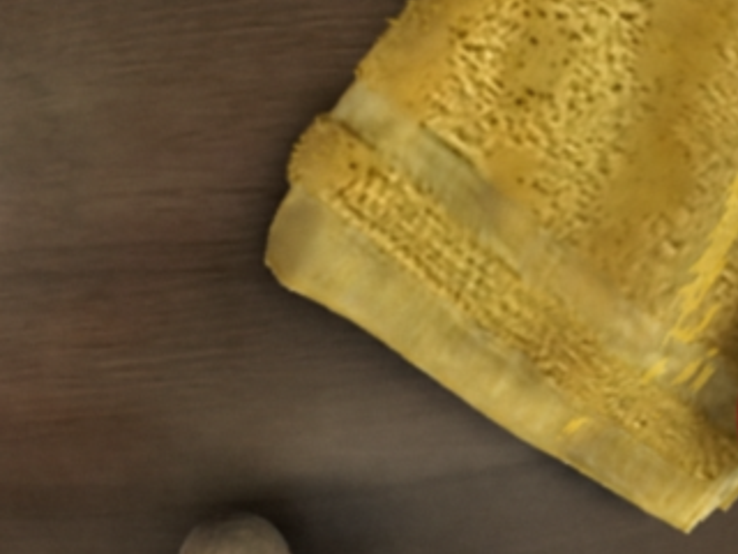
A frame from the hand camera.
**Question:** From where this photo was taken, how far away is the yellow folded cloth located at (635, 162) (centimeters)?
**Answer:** 16.0

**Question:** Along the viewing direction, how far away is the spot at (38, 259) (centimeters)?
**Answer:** 18.5

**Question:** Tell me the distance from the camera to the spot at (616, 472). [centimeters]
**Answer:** 19.9

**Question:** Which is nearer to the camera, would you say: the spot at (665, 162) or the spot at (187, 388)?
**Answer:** spot at (665, 162)

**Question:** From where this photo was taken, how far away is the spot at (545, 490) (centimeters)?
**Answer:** 22.3

